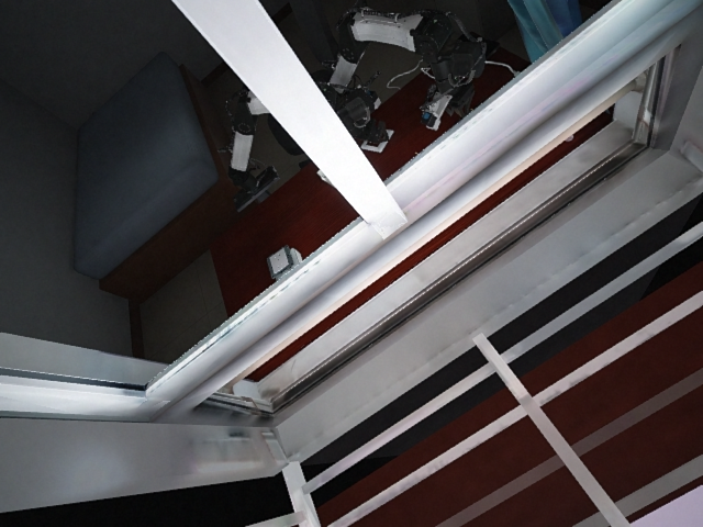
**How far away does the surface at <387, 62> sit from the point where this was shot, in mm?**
2593 mm.

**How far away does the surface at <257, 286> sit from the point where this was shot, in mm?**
1204 mm.

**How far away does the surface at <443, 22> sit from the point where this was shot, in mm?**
826 mm.

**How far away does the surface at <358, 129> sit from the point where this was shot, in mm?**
1116 mm.

